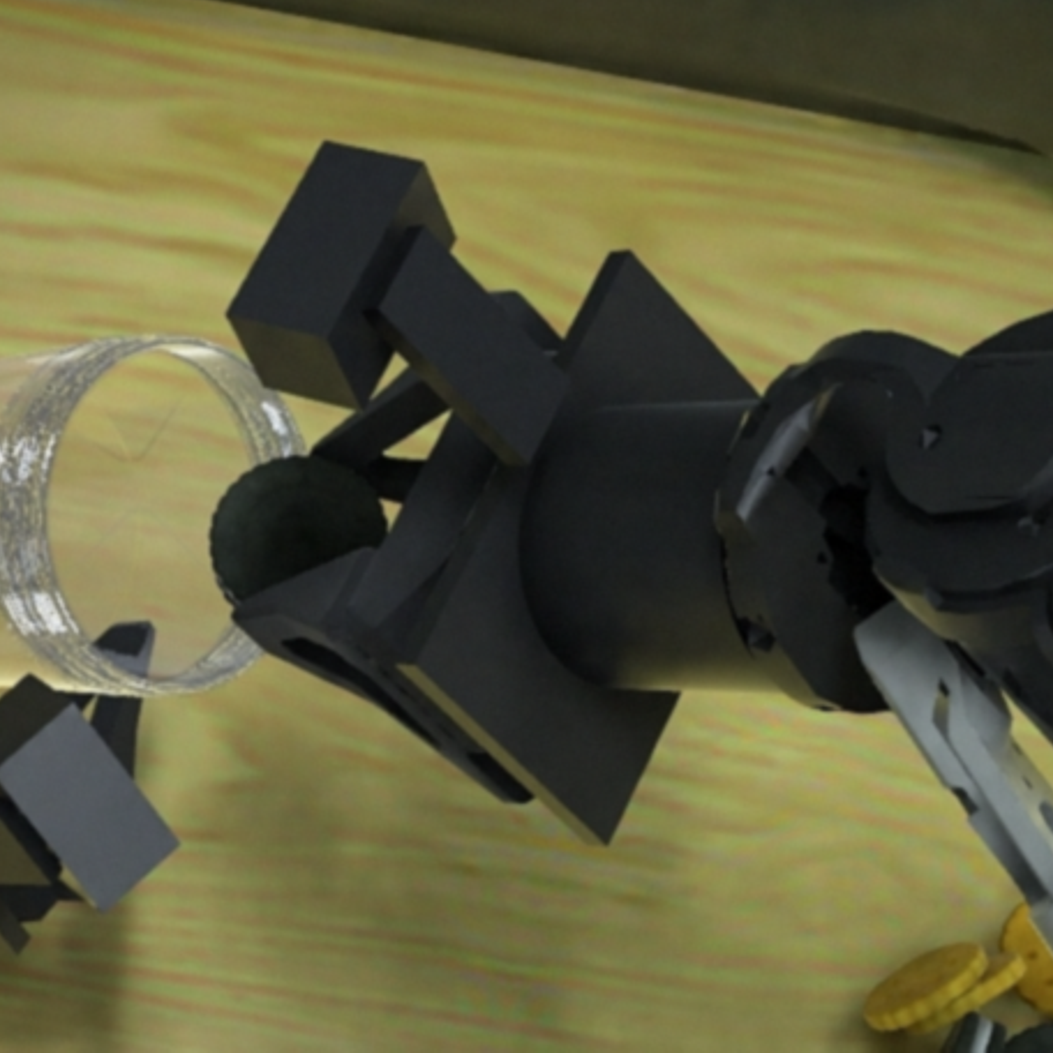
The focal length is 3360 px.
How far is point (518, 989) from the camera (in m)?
0.87
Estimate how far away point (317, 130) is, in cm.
97.9
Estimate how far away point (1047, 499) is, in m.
0.56
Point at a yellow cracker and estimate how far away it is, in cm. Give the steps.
Location: (989, 987)
Endpoints: (909, 1032), (1020, 958)
Size in pixels = sqrt((1020 - 909)**2 + (1032 - 958)**2) = 133 px
True size ~ 3.4 cm
Depth = focal length * true size / size in pixels = 3360 * 3.4 / 133 = 85.9 cm
